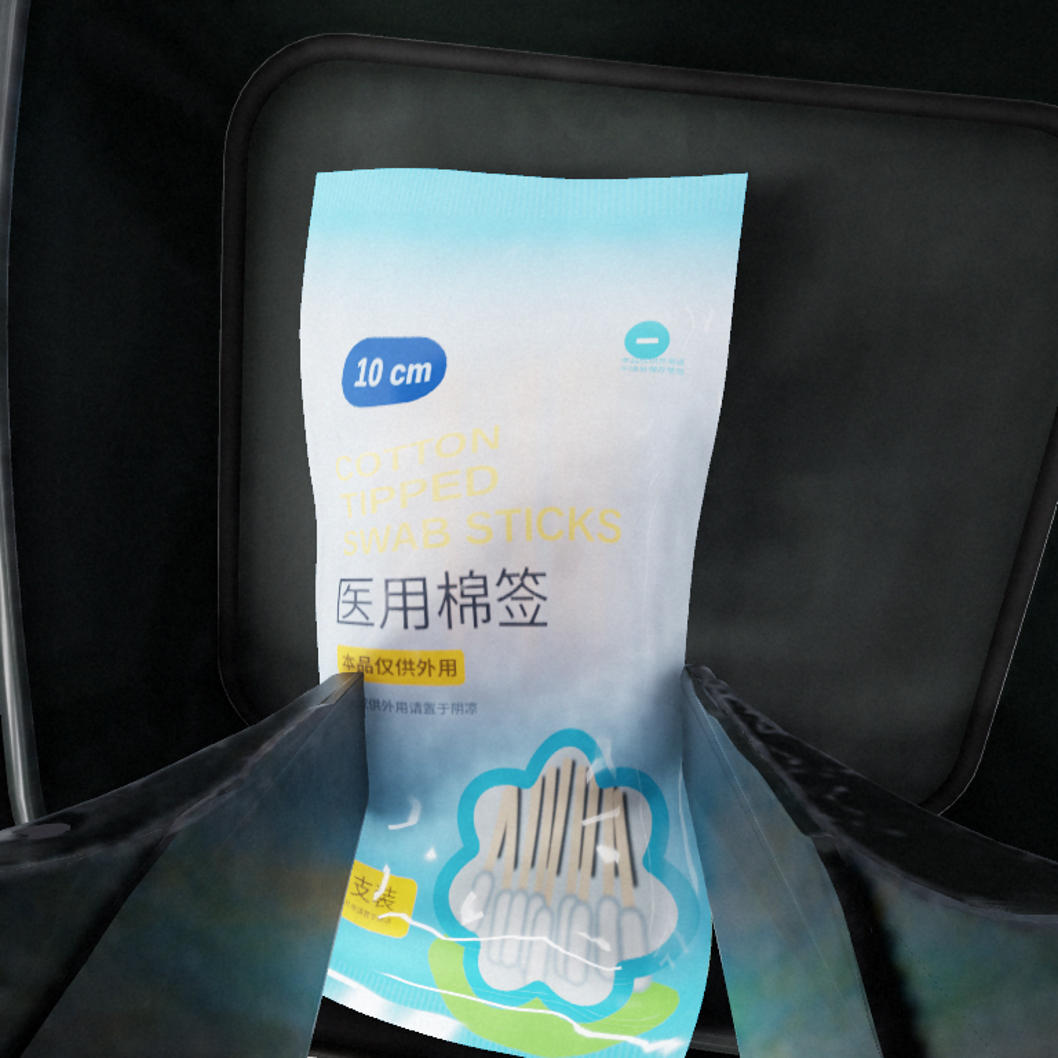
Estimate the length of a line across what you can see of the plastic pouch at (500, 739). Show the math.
Physical span ≈ 17.8 cm
Edges: (486, 1049), (527, 176)
Apparent span = √((527 - 486)² + (1049 - 176)²) = 874 px
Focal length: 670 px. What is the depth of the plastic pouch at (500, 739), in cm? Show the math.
Distance from the camera = focal length · physical span / apparent span = 670 · 17.8 / 874 = 13.6 cm
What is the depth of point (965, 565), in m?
0.192
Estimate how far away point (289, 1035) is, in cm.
9.7
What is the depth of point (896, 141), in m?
0.172
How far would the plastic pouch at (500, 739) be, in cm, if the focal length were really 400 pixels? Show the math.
Distance from the camera = focal length · physical span / apparent span = 400 · 17.8 / 874 = 8.1 cm
